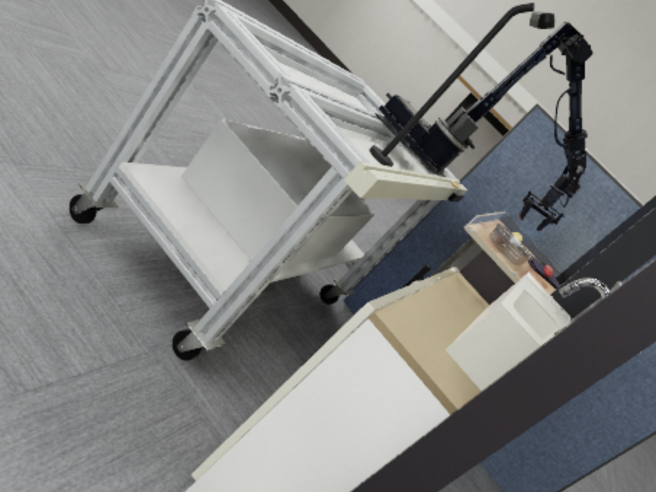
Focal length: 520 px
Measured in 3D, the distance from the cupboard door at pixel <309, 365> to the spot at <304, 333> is 68.8 centimetres.
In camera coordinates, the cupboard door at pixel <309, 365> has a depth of 68.1 centimetres.
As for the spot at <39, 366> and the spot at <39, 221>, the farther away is the spot at <39, 221>.
